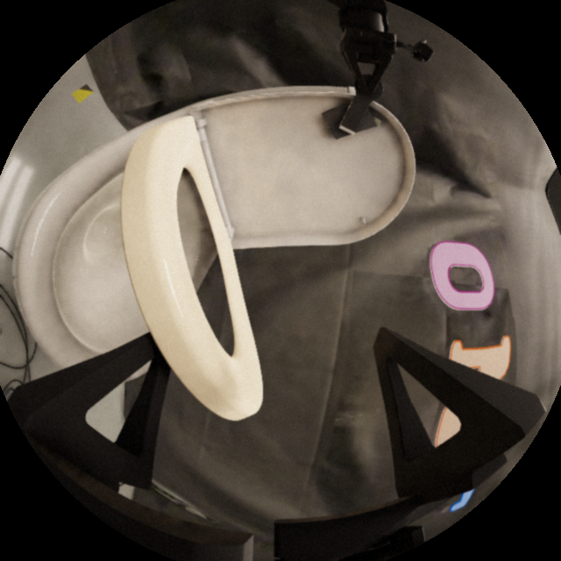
As seen in the photo, which lies farther from the camera: the white toilet lid at (x=350, y=171) or the cream toilet seat at (x=173, y=285)? The white toilet lid
As seen in the photo, which lies farther from the camera: pixel (x=227, y=74) or pixel (x=391, y=413)? Pixel (x=227, y=74)
As seen in the photo, which lies farther from the camera: pixel (x=351, y=170) or pixel (x=397, y=373)? Pixel (x=351, y=170)
As seen in the photo, which lies farther from the camera: pixel (x=121, y=267) or pixel (x=145, y=155)? Pixel (x=121, y=267)
Distance of pixel (x=196, y=342) from the lens? Round it. Roughly 3 inches
